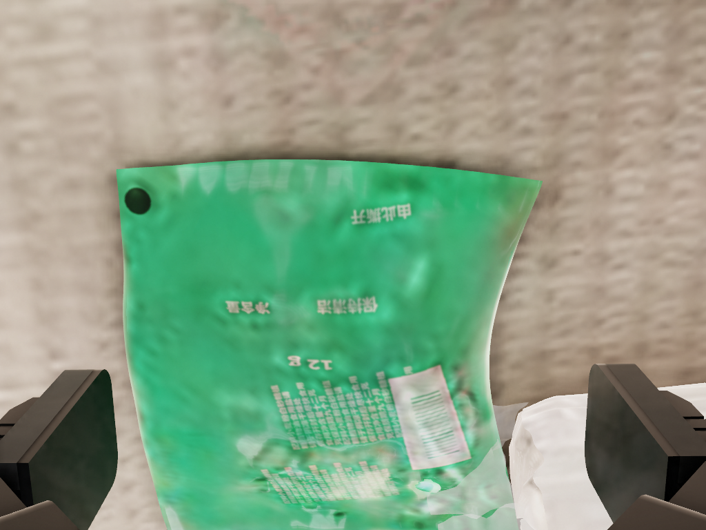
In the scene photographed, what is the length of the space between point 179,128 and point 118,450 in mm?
83

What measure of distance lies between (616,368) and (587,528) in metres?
0.037

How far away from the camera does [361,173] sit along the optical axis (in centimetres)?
16.5

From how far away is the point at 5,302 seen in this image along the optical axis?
185 millimetres

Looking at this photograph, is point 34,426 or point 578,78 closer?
point 34,426

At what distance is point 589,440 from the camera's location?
0.147 metres

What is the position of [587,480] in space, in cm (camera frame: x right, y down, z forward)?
(4.5, 4.2, 15.9)

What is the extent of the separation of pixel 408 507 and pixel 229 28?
11.4cm

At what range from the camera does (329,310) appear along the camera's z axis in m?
0.164

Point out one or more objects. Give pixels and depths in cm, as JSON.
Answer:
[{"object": "green packet", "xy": [286, 349], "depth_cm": 16.8}]

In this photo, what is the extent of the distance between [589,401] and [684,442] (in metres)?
0.034

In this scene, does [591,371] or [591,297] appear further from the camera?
[591,297]

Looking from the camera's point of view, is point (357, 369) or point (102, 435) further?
point (357, 369)

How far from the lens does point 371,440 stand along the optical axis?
0.566 ft

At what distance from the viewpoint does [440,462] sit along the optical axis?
177 mm

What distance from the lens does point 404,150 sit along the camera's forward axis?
172mm

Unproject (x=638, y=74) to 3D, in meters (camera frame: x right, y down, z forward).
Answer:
(0.058, -0.039, 0.167)

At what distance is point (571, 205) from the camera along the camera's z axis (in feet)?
0.582
